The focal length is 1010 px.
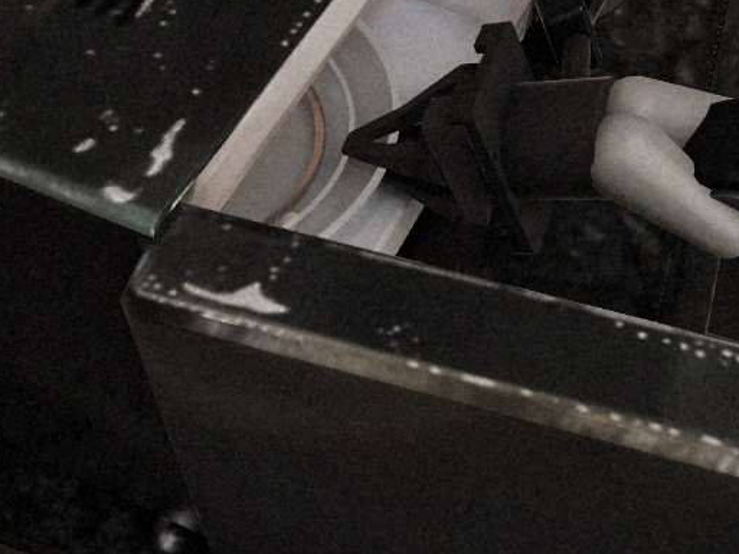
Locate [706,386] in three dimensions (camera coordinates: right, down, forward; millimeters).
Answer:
(81, 26, 241)

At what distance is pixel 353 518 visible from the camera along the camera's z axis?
1.089 ft

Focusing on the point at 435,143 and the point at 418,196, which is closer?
the point at 435,143

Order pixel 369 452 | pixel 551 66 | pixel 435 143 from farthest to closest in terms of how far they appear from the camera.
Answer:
1. pixel 551 66
2. pixel 435 143
3. pixel 369 452

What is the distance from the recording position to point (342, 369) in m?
0.244

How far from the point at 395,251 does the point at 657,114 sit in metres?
0.169

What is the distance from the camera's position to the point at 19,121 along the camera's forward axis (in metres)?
0.272

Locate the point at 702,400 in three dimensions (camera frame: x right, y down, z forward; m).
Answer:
(0.080, 0.030, 0.238)

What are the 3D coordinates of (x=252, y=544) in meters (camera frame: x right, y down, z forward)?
(-0.045, 0.103, 0.390)

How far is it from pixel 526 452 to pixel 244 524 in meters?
0.153

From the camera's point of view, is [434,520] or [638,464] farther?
[434,520]

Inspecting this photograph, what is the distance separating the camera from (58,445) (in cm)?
46.6

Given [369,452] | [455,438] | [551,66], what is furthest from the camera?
[551,66]

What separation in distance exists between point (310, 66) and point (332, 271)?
0.318 feet

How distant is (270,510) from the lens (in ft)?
1.145

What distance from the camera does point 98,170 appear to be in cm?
26.2

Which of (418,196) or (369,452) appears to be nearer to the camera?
(369,452)

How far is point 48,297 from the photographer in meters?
0.321

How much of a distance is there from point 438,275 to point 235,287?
0.051 meters

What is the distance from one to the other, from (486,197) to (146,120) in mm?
244

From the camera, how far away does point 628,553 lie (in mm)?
290

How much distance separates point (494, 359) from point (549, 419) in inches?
0.77

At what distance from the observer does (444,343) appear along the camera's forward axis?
245mm
